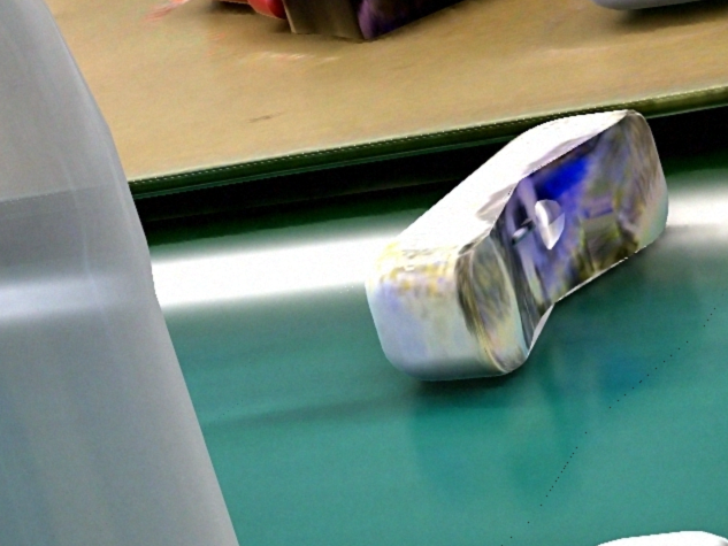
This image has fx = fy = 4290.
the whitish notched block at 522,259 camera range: 88 cm
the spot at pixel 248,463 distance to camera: 85 cm
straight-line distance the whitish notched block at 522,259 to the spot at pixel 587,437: 8 cm
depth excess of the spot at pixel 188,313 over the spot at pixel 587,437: 15 cm
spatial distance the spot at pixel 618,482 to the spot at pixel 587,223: 12 cm
